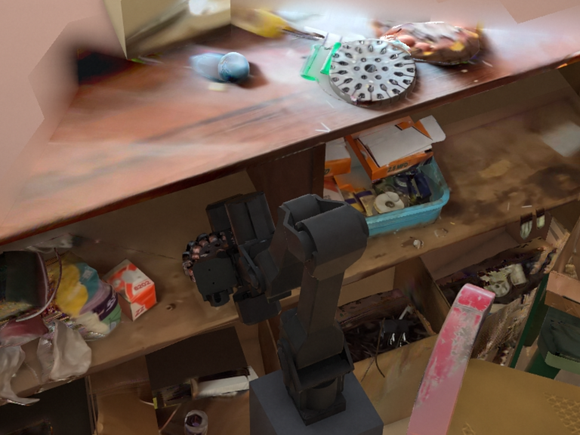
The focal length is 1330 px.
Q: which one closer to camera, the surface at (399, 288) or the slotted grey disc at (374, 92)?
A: The slotted grey disc at (374, 92), it seems.
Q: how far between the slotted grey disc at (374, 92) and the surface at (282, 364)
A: About 0.39 m apart.
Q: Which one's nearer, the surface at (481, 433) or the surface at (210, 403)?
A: It's the surface at (481, 433).
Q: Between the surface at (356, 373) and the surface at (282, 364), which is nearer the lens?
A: The surface at (282, 364) sits closer.
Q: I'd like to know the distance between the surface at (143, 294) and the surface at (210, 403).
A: Close to 0.33 m.
